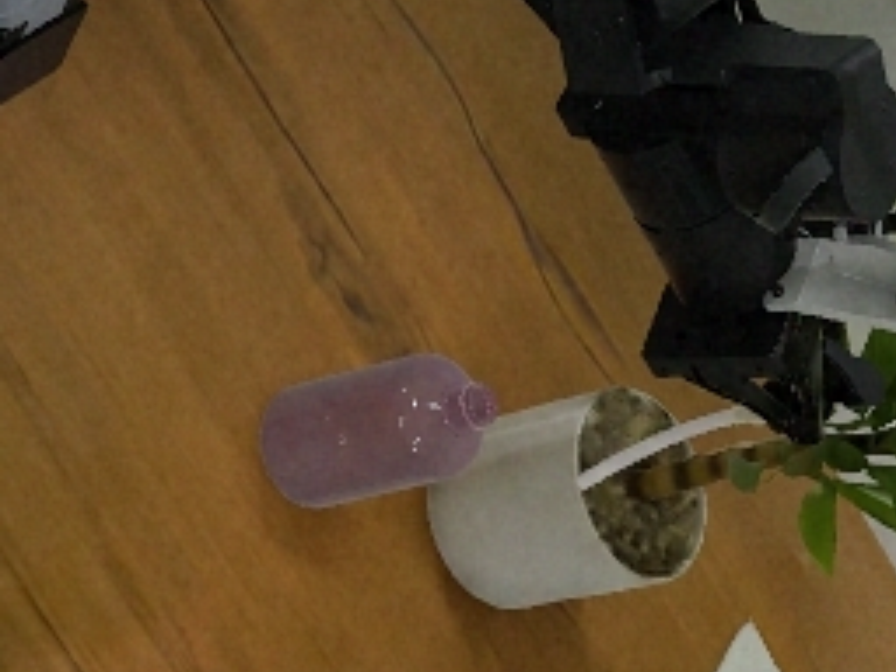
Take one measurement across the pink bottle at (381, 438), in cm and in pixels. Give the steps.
Real size ≈ 6.3 cm
Endpoints: (364, 367), (394, 489)
Size in pixels = √((394 - 364)² + (489 - 367)²) = 126 px
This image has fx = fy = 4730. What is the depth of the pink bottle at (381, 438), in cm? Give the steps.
Distance from the camera = focal length · real size / size in pixels = 4730 · 6.3 / 126 = 236.5 cm
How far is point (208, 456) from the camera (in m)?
2.374
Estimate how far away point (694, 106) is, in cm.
191.7
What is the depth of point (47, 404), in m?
2.290
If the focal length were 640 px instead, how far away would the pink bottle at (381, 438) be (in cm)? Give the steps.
Distance from the camera = focal length · real size / size in pixels = 640 · 6.3 / 126 = 32.0 cm
